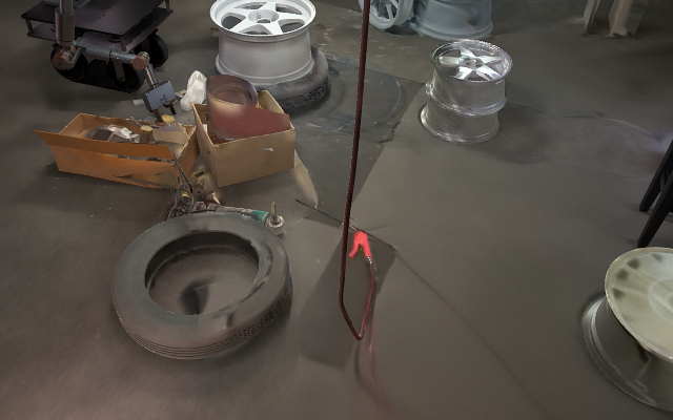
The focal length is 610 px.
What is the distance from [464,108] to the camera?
2.751m

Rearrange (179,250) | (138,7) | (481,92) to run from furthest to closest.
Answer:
1. (138,7)
2. (481,92)
3. (179,250)

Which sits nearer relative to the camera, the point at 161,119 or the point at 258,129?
the point at 258,129

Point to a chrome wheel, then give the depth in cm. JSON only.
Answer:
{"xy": [452, 92], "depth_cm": 273.7}

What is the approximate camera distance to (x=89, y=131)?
2.662 metres

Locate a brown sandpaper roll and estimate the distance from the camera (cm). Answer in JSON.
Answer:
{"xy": [227, 119], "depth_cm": 248.1}

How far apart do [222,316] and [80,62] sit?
1757mm

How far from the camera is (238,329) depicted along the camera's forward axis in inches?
75.30

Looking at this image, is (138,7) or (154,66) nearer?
(138,7)

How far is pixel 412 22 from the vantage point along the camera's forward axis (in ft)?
12.110

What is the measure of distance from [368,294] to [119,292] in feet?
2.742

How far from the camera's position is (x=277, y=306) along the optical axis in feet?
6.615

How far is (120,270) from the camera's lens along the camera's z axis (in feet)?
6.750

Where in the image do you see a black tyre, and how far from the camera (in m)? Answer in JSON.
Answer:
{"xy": [272, 256], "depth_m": 2.118}

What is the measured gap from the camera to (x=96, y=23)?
9.128ft

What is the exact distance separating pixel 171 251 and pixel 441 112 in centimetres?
137.5

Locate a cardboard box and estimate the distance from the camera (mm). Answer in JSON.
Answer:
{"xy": [70, 152], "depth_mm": 2516}

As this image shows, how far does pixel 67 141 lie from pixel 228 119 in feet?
2.089

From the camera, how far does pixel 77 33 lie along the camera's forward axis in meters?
2.821

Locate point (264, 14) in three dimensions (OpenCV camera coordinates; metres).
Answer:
(-0.349, -0.950, 2.974)

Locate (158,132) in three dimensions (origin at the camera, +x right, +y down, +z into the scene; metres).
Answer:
(-0.750, -0.325, 2.585)
